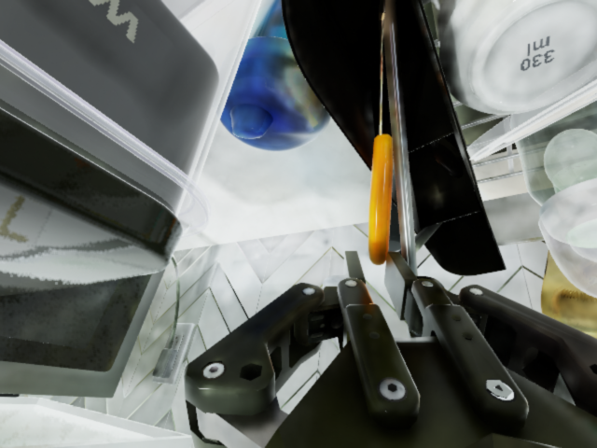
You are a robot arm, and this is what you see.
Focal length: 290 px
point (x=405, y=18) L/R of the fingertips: right
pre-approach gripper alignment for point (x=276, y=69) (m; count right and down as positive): [-0.051, -0.107]
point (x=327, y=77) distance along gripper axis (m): 0.013
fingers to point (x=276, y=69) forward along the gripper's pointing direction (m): 0.023
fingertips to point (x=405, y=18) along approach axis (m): 0.063
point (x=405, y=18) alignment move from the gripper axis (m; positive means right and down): [0.027, -0.145]
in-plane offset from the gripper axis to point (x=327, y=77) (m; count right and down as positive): [-0.024, -0.102]
